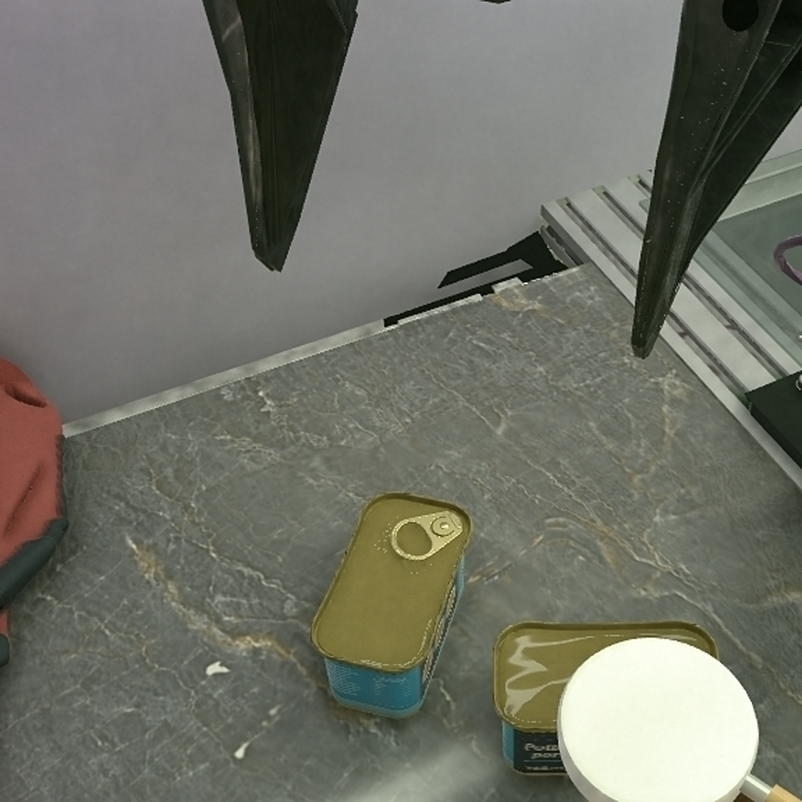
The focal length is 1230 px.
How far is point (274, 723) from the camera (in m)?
0.574
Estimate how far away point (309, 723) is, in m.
0.574
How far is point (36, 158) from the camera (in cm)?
64.8
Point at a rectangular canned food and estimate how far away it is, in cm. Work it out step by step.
Pixel: (400, 628)
Edges: (351, 708), (425, 497)
Apparent span = sqrt((425 - 351)^2 + (708 - 497)^2) = 224 px
Physical span: about 10.6 cm
Distance = focal length * physical span / apparent span = 1230 * 10.6 / 224 = 58.2 cm
